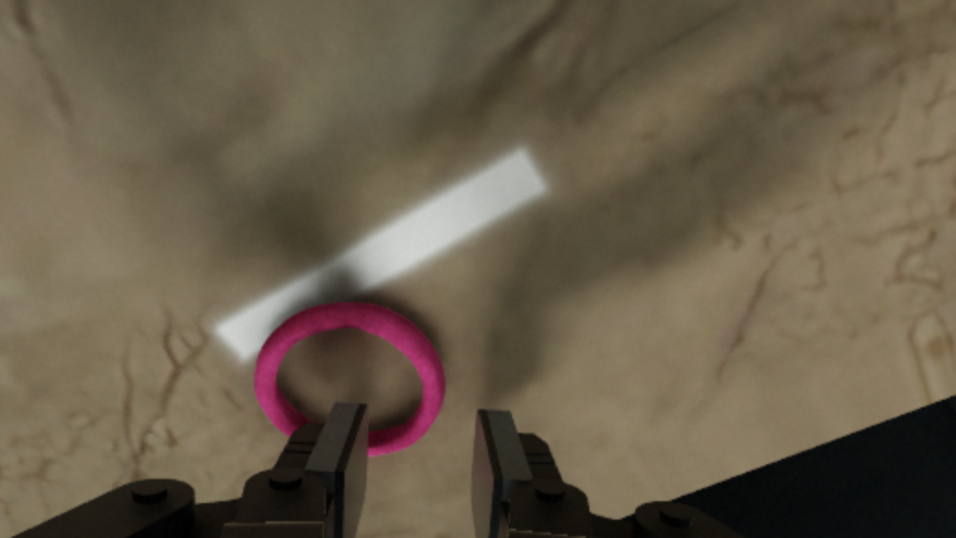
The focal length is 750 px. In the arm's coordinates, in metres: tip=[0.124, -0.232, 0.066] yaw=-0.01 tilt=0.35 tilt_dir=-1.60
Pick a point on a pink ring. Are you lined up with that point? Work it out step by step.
Pink ring: at (424, 349)
Going straight down, the gripper lands at: (422, 418)
Gap right in the image ~ 0.000 m
Gap up in the image ~ 0.018 m
Image right, in the arm's axes = (cos(yaw), sin(yaw)) = (cos(-0.01), sin(-0.01)) = (1.000, -0.010)
Image up, in the arm's axes = (-sin(yaw), cos(yaw)) = (0.010, 1.000)
Move = gap right * image right + gap up * image up = 0.000 * (1.000, -0.010) + 0.018 * (0.010, 1.000) = (0.000, 0.018) m
Goal = tip + move = (0.124, -0.232) + (0.000, 0.018) = (0.124, -0.214) m
Length of the move = sqrt(0.000**2 + 0.018**2) = 0.018 m
Lined up (within 0.02 m)? 0.018 < 0.02, so yes
